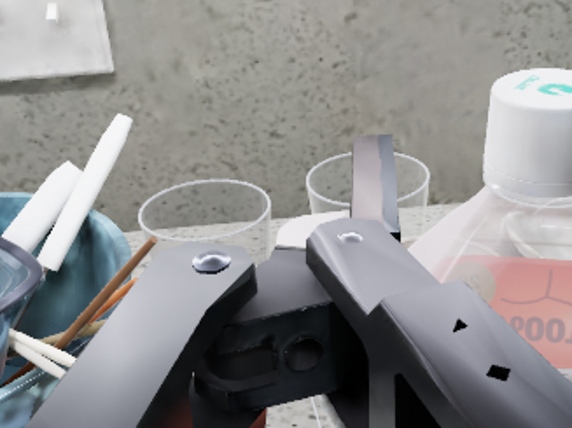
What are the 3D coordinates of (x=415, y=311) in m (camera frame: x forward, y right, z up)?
(0.097, 0.014, -0.011)

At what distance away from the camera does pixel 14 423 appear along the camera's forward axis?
1.527 feet

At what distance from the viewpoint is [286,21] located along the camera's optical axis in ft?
2.365

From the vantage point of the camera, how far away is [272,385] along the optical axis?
0.399 feet

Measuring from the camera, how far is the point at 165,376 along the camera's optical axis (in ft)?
0.320

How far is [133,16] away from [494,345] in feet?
2.169

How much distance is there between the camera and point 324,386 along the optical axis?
0.124 m

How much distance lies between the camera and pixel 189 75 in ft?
2.427

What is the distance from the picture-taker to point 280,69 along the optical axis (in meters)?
0.740

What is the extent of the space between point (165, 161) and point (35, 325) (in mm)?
196

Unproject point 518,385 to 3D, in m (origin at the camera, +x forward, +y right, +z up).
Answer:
(0.085, 0.022, -0.017)

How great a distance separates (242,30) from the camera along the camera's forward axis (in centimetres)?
72.3

